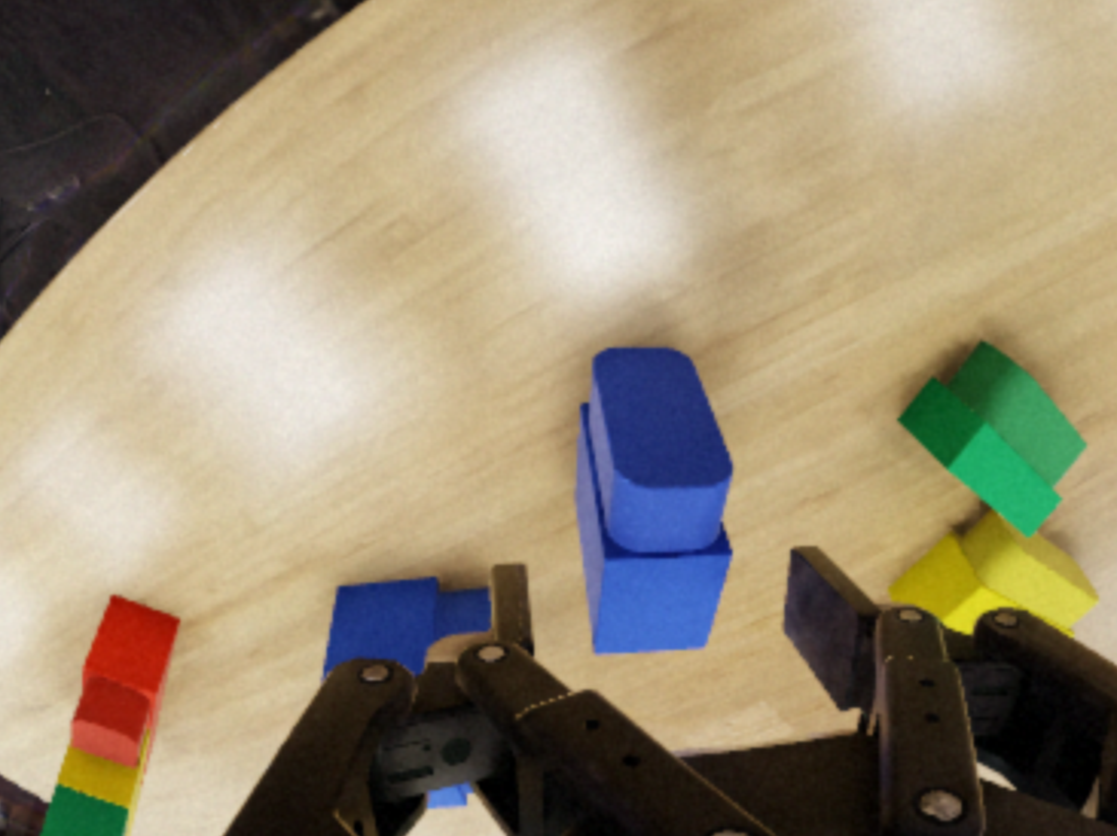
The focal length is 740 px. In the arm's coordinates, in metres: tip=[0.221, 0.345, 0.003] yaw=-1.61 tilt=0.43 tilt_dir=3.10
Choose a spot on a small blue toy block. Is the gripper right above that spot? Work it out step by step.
Small blue toy block: at (645, 599)
Going straight down, the gripper lands at: (654, 571)
Error right in the picture ~ -0.002 m
Error up in the picture ~ -0.010 m
Picture right, in the arm's axes = (cos(yaw), sin(yaw)) = (cos(-1.61), sin(-1.61)) = (-0.039, -0.999)
Picture up, in the arm's axes = (-sin(yaw), cos(yaw)) = (0.999, -0.039)
Move = error right * picture right + error up * picture up = -0.002 * (-0.039, -0.999) + (-0.010) * (0.999, -0.039) = (-0.010, 0.002) m
Target = tip + move = (0.221, 0.345) + (-0.010, 0.002) = (0.211, 0.347) m
Length of the move = sqrt((-0.010)**2 + 0.002**2) = 0.010 m
Lined up (within 0.02 m)? 0.010 < 0.02, so yes
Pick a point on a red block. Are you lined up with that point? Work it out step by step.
Red block: at (132, 678)
Going straight down, the gripper lands at: (654, 571)
Error right in the picture ~ -0.183 m
Error up in the picture ~ -0.089 m
Picture right, in the arm's axes = (cos(yaw), sin(yaw)) = (cos(-1.61), sin(-1.61)) = (-0.039, -0.999)
Picture up, in the arm's axes = (-sin(yaw), cos(yaw)) = (0.999, -0.039)
Move = error right * picture right + error up * picture up = -0.183 * (-0.039, -0.999) + (-0.089) * (0.999, -0.039) = (-0.082, 0.186) m
Target = tip + move = (0.221, 0.345) + (-0.082, 0.186) = (0.139, 0.531) m
Length of the move = sqrt((-0.082)**2 + 0.186**2) = 0.203 m
Lined up (within 0.02 m)? 0.203 >= 0.02, so no
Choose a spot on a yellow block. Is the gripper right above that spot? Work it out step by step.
Yellow block: at (77, 761)
Going straight down, the gripper lands at: (654, 571)
Error right in the picture ~ -0.211 m
Error up in the picture ~ -0.110 m
Picture right, in the arm's axes = (cos(yaw), sin(yaw)) = (cos(-1.61), sin(-1.61)) = (-0.039, -0.999)
Picture up, in the arm's axes = (-sin(yaw), cos(yaw)) = (0.999, -0.039)
Move = error right * picture right + error up * picture up = -0.211 * (-0.039, -0.999) + (-0.110) * (0.999, -0.039) = (-0.102, 0.215) m
Target = tip + move = (0.221, 0.345) + (-0.102, 0.215) = (0.119, 0.560) m
Length of the move = sqrt((-0.102)**2 + 0.215**2) = 0.238 m
Lined up (within 0.02 m)? 0.238 >= 0.02, so no
